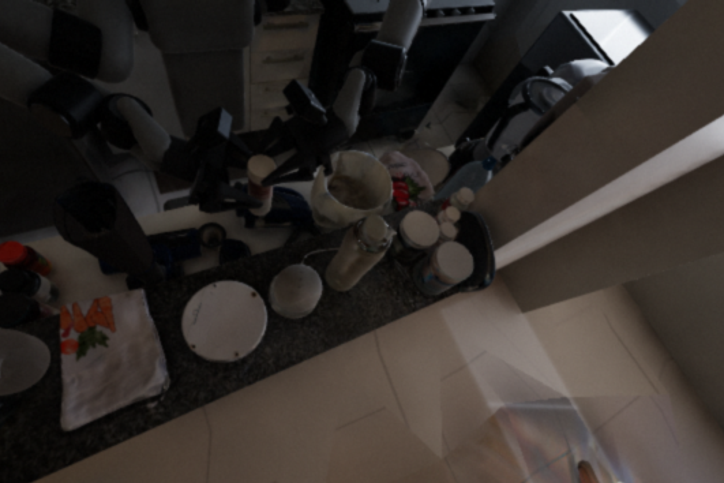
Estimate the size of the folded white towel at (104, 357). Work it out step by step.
Actual span ≈ 20.6 cm
Edge pixels: (92, 299), (116, 409)
Apparent span = √((116 − 92)² + (409 − 299)²) = 113 px
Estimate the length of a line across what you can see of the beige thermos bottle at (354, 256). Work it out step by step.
Actual span ≈ 6.7 cm
Edge pixels: (341, 247), (370, 268)
Apparent span = √((370 − 341)² + (268 − 247)²) = 36 px
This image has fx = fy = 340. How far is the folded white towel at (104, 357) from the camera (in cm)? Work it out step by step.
Distance = focal length × actual span / apparent span = 340 × 20.6 / 113 = 62.0 cm
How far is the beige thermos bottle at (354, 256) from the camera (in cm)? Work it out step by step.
Distance = focal length × actual span / apparent span = 340 × 6.7 / 36 = 63.3 cm
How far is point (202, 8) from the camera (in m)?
0.61
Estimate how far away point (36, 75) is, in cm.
40.3
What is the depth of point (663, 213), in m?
1.33
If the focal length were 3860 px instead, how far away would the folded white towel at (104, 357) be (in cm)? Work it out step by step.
Distance = focal length × actual span / apparent span = 3860 × 20.6 / 113 = 703.7 cm
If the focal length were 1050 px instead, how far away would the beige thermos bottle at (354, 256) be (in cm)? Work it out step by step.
Distance = focal length × actual span / apparent span = 1050 × 6.7 / 36 = 195.4 cm
